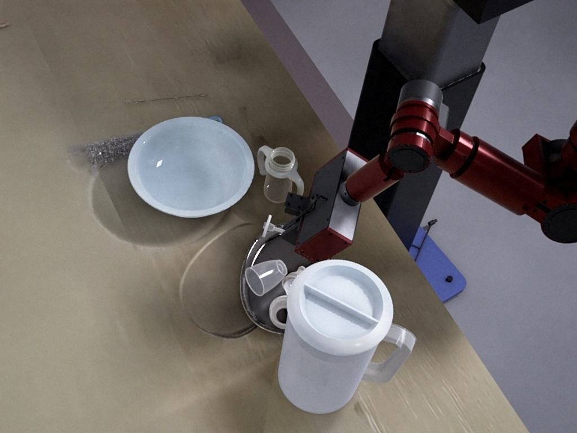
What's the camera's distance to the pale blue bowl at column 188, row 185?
about 1.37 m

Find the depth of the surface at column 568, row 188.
about 1.13 m

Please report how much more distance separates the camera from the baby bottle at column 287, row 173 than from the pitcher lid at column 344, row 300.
about 0.26 m

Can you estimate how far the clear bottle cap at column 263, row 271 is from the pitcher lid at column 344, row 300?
about 0.23 m

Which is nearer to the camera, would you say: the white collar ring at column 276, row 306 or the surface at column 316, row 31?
the white collar ring at column 276, row 306

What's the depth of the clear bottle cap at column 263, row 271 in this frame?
about 1.24 m

